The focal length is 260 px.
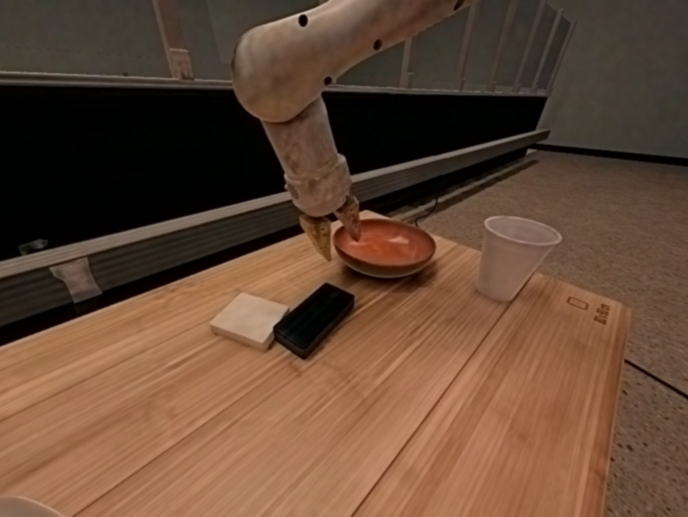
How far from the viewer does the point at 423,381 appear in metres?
0.33

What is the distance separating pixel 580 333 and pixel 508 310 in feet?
0.31

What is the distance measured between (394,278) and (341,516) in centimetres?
35.8

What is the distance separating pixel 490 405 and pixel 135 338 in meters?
0.48

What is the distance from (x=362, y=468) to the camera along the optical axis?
248mm

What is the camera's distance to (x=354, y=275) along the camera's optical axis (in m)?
0.52

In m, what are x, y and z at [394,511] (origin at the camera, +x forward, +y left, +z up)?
(0.223, -0.043, -0.216)

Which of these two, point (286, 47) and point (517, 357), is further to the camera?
point (517, 357)

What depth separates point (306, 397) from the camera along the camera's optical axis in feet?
0.99

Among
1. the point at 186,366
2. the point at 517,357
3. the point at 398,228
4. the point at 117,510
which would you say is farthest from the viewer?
the point at 398,228

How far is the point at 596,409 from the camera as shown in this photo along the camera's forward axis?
312mm

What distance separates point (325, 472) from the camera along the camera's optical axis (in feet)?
0.79

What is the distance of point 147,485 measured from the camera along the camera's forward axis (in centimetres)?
22.3

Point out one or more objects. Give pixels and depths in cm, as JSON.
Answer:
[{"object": "white cup", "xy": [502, 243], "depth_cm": 40.9}, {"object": "black flat box", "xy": [296, 329], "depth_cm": 35.3}, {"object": "cream square block", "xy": [251, 329], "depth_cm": 35.8}, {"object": "orange bowl", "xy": [375, 250], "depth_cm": 58.1}]

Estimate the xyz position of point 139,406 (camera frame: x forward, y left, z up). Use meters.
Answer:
(0.279, 0.233, -0.169)

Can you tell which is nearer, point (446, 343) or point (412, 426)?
point (412, 426)

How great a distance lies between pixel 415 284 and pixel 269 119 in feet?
1.21

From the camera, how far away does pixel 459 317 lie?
1.402 ft
